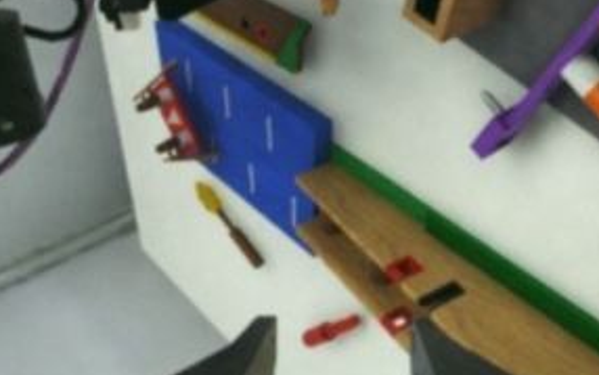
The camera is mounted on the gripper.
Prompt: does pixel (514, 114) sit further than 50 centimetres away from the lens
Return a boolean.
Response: false

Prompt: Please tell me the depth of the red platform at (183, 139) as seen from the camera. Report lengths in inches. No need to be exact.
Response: The camera is 24 inches from the red platform at (183, 139).

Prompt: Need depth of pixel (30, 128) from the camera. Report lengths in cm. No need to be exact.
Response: Maybe 38 centimetres.

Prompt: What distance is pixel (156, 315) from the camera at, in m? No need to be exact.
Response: Depth: 0.92 metres.

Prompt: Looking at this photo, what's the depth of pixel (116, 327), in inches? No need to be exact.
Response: Around 36 inches.

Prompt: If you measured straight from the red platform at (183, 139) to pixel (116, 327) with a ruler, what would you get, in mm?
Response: They're about 384 millimetres apart.

